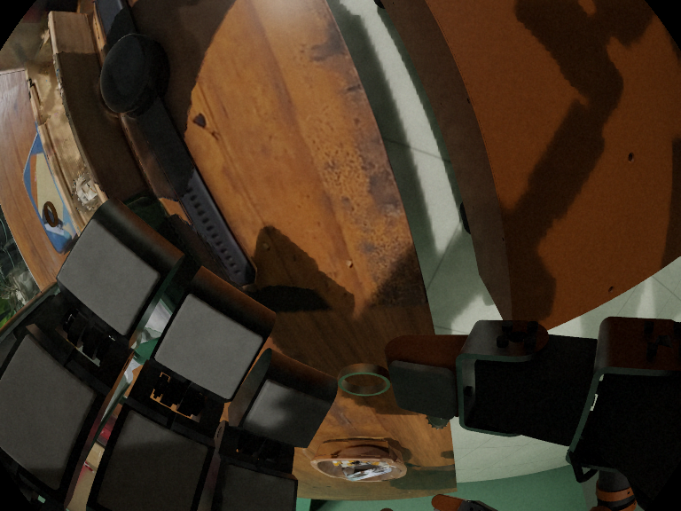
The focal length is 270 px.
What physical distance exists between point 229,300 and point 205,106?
3.94 inches

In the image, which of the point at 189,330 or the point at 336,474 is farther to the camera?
the point at 336,474

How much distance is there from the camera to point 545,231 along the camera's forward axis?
0.713ft

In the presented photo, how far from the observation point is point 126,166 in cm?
11.8

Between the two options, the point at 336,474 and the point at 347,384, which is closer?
the point at 347,384

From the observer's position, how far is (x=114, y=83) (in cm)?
9.1

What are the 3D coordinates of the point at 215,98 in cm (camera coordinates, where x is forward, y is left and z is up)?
(10.8, 6.1, 7.6)

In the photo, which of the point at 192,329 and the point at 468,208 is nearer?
the point at 192,329

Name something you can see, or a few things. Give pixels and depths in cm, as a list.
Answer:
- small ring (356, 370): 9.5 cm
- black smartwatch (136, 64): 8.7 cm

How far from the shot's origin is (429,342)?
0.09m

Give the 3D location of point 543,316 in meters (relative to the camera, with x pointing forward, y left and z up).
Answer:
(0.266, -0.249, -0.075)

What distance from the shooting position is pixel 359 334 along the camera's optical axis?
16.9 centimetres

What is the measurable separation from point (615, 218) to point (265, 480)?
37.8cm

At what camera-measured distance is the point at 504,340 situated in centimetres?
6.6

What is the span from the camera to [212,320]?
0.07 metres

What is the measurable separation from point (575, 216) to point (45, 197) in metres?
0.48

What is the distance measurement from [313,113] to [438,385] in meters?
0.12

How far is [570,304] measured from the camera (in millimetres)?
254
